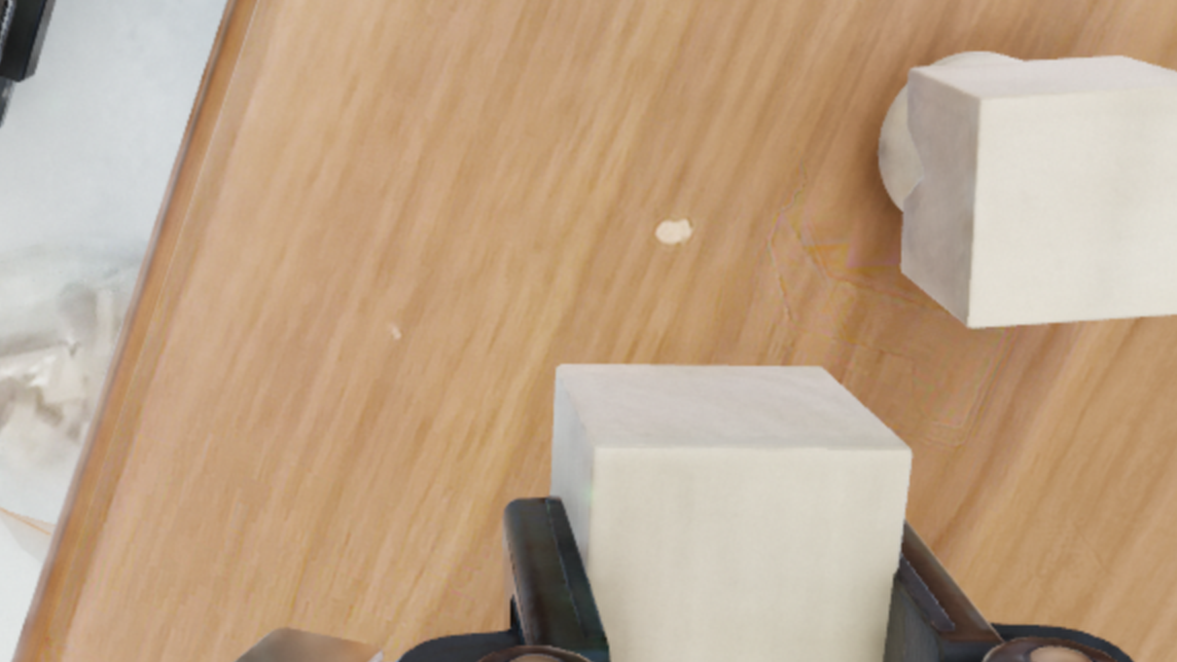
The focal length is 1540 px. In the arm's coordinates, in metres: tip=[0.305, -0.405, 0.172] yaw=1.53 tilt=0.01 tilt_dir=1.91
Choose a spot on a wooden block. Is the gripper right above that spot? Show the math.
Wooden block: at (1077, 146)
Where the gripper would land: (584, 335)
Error right in the picture ≈ 0.052 m
Error up in the picture ≈ 0.041 m
Picture right, in the arm's axes = (cos(yaw), sin(yaw)) = (cos(1.53), sin(1.53)) = (0.041, 0.999)
Picture up, in the arm's axes = (-sin(yaw), cos(yaw)) = (-0.999, 0.041)
Move = error right * picture right + error up * picture up = 0.052 * (0.041, 0.999) + 0.041 * (-0.999, 0.041) = (-0.039, 0.054) m
Target = tip + move = (0.305, -0.405) + (-0.039, 0.054) = (0.266, -0.351) m
Distance to move = sqrt((-0.039)^2 + 0.054^2) = 0.067 m
Lined up (within 0.02 m)? 0.067 >= 0.02, so no
